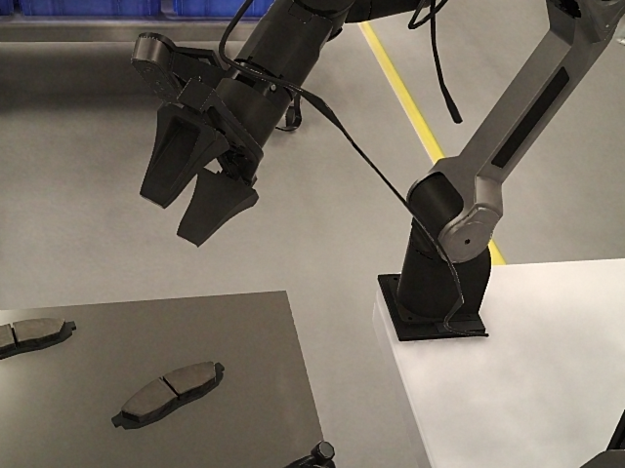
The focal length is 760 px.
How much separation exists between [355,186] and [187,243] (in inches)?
24.67

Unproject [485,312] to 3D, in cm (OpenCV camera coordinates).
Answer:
(20.7, 9.4, 91.2)

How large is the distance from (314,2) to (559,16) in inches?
10.38

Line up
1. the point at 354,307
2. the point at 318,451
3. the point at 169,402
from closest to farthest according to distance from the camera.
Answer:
the point at 318,451
the point at 169,402
the point at 354,307

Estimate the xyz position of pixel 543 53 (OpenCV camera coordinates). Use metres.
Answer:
(0.226, -0.178, 0.748)

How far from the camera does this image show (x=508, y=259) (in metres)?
2.28

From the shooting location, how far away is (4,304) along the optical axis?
1988mm

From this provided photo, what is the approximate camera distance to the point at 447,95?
2.199ft

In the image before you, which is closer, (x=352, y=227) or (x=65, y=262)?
(x=65, y=262)

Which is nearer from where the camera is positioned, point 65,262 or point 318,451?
point 318,451

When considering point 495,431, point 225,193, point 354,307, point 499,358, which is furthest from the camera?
point 354,307

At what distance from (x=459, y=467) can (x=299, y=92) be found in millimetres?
399

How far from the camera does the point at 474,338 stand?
87.4 centimetres

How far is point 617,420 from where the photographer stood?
0.79m

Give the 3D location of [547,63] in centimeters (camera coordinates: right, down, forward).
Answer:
(22.8, -16.5, 74.0)

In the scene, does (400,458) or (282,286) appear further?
(282,286)

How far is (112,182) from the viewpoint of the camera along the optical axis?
2.48 m

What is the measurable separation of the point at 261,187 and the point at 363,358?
0.81 meters

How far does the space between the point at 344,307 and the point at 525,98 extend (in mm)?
1356

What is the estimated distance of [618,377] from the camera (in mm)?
838

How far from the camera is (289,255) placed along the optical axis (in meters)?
2.23

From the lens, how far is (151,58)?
1.902 ft

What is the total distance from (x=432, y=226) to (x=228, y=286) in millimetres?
1352
